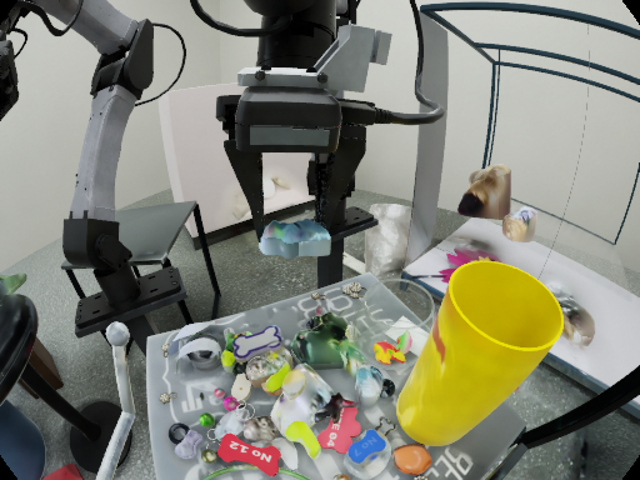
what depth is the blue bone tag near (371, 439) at 18.4 centimetres
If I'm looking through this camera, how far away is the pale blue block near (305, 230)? 18.3 centimetres
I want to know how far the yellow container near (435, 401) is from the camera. 15.0 centimetres
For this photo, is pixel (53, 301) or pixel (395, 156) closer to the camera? pixel (53, 301)
